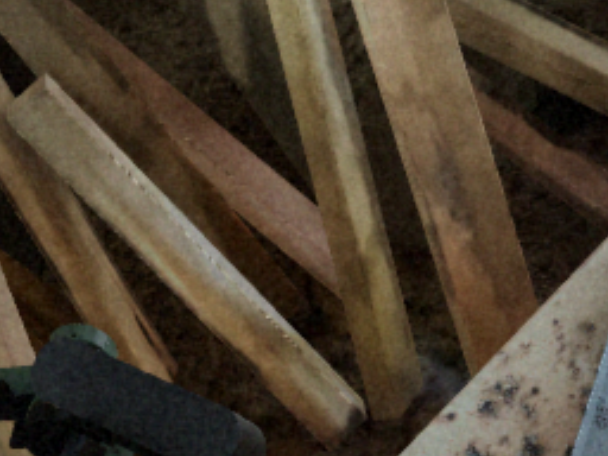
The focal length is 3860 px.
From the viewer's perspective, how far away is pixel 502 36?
3.78 metres

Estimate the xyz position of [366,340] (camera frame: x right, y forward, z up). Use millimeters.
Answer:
(59, 3614, -106)

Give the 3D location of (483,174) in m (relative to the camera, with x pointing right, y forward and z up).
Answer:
(0.158, 3.396, 0.047)

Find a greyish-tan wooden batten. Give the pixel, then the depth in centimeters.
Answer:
(473, 20), 377.9 centimeters

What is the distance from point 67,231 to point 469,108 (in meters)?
0.44

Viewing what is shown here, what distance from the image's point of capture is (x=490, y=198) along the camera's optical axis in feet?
11.18

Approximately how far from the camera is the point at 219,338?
3580mm

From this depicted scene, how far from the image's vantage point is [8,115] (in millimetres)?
3530

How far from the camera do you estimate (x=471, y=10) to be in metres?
3.79

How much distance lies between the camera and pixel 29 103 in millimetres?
3506

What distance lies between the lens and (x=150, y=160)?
143.16 inches

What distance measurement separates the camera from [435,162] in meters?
3.38

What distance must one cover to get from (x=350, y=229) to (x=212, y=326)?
0.513 ft
